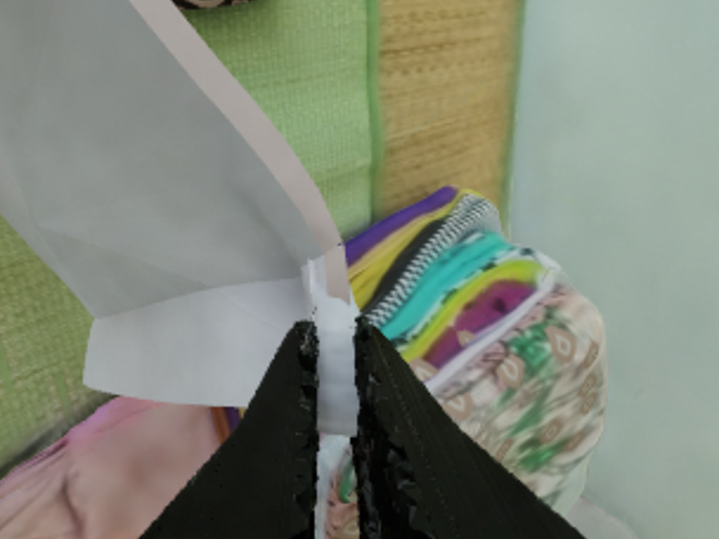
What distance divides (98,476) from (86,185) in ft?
1.07

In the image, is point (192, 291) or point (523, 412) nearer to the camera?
point (192, 291)

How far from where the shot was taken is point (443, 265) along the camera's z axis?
492mm

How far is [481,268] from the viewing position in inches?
19.49

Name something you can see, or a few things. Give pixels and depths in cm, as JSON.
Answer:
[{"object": "pink clothes", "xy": [119, 412], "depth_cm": 42.3}, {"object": "white folded cloth", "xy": [83, 67], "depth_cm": 10.5}]

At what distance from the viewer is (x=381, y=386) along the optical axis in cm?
7.3

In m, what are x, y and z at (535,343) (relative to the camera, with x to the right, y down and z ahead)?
(0.130, 0.053, 0.438)

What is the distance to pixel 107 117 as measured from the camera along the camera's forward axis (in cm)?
11.2

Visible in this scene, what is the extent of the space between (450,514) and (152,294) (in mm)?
140

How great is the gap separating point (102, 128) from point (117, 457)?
0.36 meters

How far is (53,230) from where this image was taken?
176mm

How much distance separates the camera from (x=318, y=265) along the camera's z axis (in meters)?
0.10

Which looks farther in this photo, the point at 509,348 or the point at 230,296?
the point at 509,348

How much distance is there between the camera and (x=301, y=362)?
7.8cm

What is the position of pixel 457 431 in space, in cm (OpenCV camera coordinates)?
(1.0, 1.8, 6.4)

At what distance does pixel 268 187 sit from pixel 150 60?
31 mm

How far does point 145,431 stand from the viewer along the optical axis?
0.43 metres

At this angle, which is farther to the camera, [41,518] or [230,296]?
[41,518]
